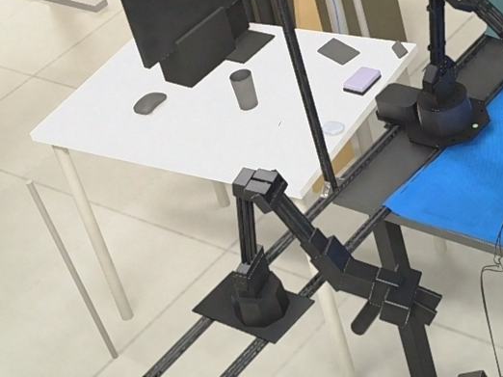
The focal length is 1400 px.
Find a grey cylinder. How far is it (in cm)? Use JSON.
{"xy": [240, 88], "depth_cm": 367.0}
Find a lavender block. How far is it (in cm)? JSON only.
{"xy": [358, 84], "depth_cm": 365.8}
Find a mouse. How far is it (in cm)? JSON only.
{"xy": [143, 104], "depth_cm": 378.6}
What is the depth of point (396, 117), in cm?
345.3
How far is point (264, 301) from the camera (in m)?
2.90
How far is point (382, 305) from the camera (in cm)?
281.5
